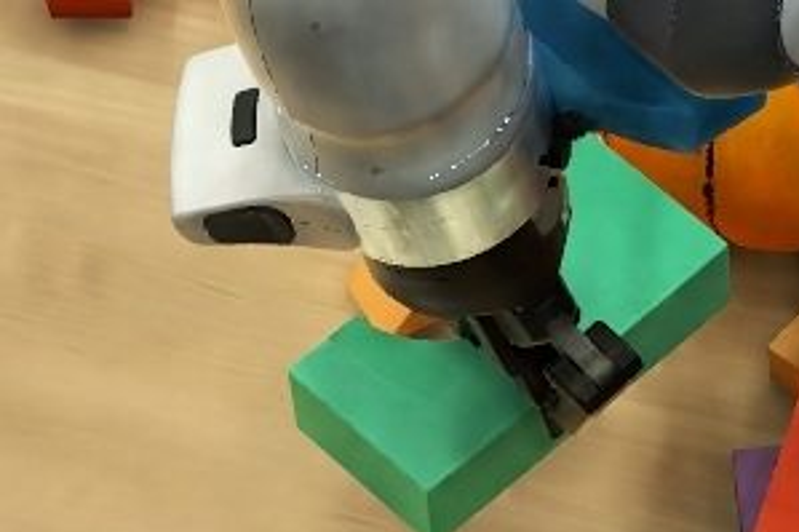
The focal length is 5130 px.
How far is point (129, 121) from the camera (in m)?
2.046
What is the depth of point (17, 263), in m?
2.012
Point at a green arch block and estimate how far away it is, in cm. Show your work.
Pixel: (466, 413)
Endpoints: (337, 331), (496, 496)
Size in pixels = sqrt((496 - 337)^2 + (496 - 331)^2) = 229 px
Physical size: about 8.3 cm
Distance from the camera = focal length * physical size / size in pixels = 5130 * 8.3 / 229 = 185.9 cm
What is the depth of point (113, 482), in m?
1.955
